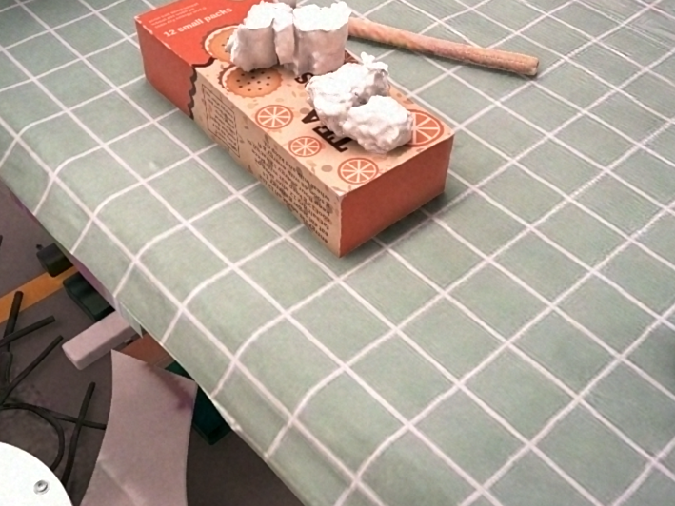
<question>which is nearer, the wooden stick at 442,48 or the surface at 359,330</question>
<answer>the surface at 359,330</answer>
<question>which is nearer, the surface at 520,504 or the crumpled tissue at 316,34</question>
<answer>the surface at 520,504</answer>
<question>which is nearer, the surface at 582,421 or the surface at 297,131</question>
<answer>the surface at 582,421</answer>
<question>which is nearer, the surface at 567,251 or the surface at 70,457</question>
<answer>the surface at 567,251</answer>
<question>Estimate the true distance between the surface at 567,251 and the wooden stick at 442,48. Answer in meters. Roughly is fine.</question>
<answer>0.20 m</answer>
<question>Depth reading at the surface at 232,284 in meters? Roughly is fine.</question>
<answer>0.45 m</answer>
